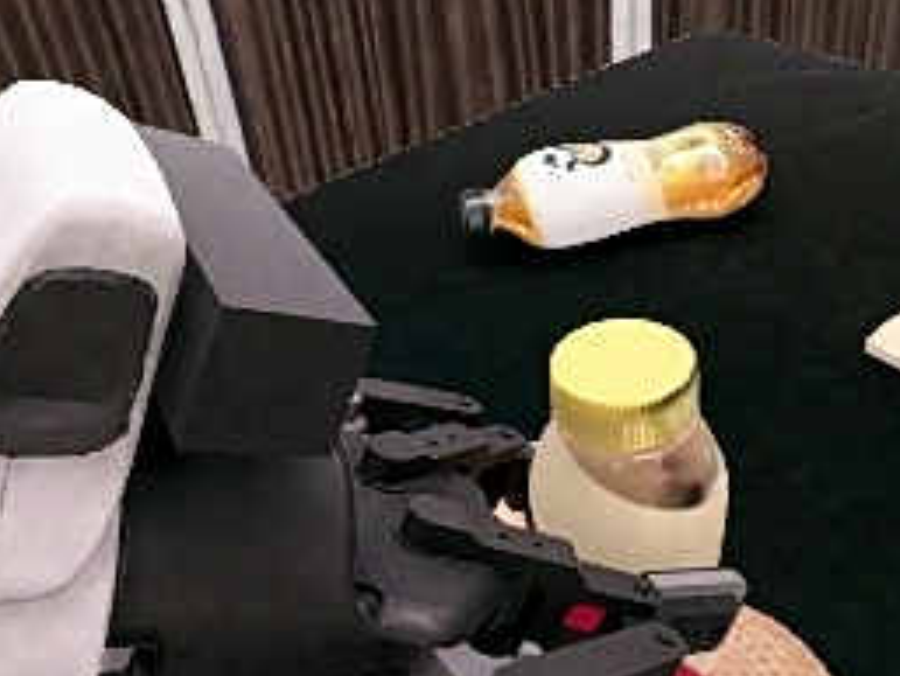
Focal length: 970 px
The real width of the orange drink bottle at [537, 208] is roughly 0.057 m.
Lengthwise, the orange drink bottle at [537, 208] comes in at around 0.198 m.
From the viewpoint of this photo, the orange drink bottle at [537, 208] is 0.644 m away.
